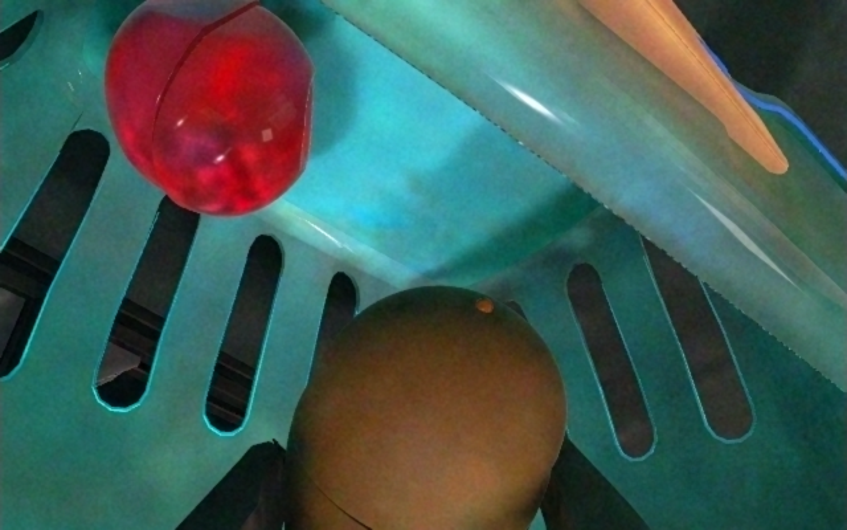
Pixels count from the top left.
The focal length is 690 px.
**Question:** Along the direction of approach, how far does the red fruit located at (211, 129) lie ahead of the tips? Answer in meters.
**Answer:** ~0.058m

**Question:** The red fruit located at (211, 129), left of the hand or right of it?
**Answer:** left

